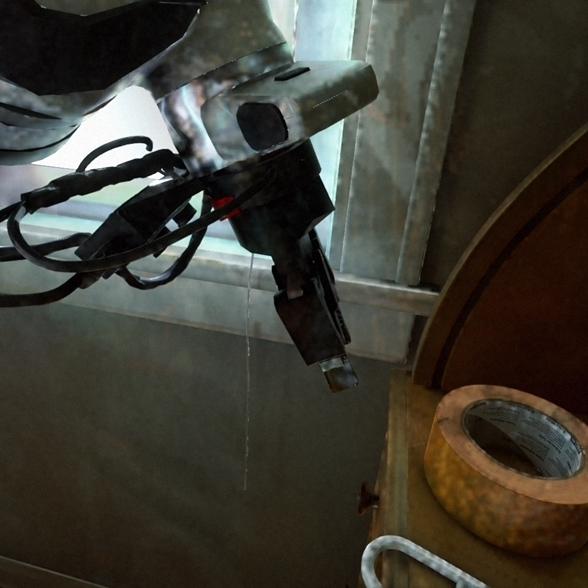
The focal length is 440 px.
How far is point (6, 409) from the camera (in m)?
0.704
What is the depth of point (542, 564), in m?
0.278
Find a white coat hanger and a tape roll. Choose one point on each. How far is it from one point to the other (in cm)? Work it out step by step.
White coat hanger: at (368, 574), depth ≈ 25.6 cm
Tape roll: at (534, 512), depth ≈ 26.8 cm
Gap in the image plane ≈ 10.7 cm
Depth gap = 26.8 − 25.6 = 1.2 cm
Distance = √(gap in the image plane² + depth gap²) = √(10.7² + 1.2²) = 10.8 cm
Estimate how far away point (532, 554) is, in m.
0.282
